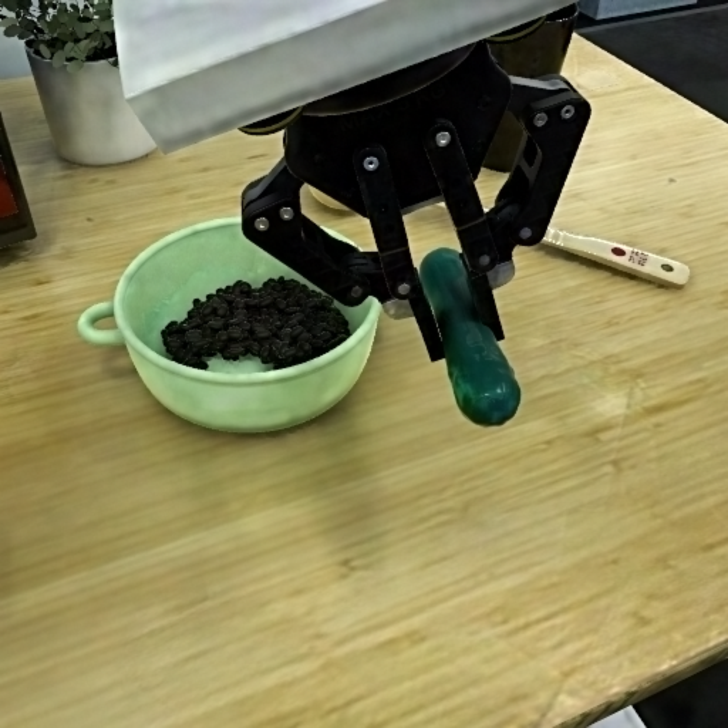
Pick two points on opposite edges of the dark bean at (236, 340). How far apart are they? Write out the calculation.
Real size ≈ 2.2 cm
Edges: (217, 352), (248, 334)
Size in the image = sqrt((248 - 217)^2 + (352 - 334)^2) = 36 px
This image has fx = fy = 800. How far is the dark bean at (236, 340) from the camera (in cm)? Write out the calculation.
Depth = focal length * real size / size in the image = 800 * 2.2 / 36 = 48.9 cm
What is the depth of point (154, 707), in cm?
33.7
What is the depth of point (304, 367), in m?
0.415
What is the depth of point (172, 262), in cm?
50.8
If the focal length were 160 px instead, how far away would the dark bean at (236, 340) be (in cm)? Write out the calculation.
Depth = focal length * real size / size in the image = 160 * 2.2 / 36 = 9.8 cm
